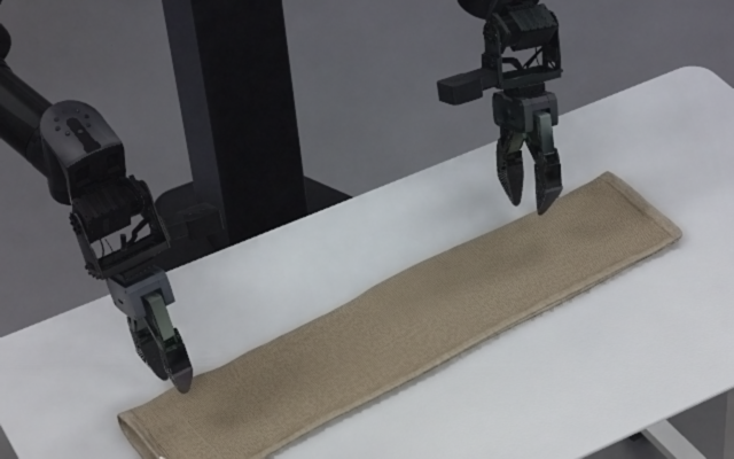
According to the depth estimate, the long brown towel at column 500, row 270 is 8 feet from the camera.
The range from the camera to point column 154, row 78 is 14 feet.
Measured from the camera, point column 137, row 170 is 13 feet away.
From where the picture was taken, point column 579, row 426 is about 8 feet away.
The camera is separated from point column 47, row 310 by 12 feet.
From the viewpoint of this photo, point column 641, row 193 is 9 feet away.
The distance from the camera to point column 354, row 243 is 9 feet.
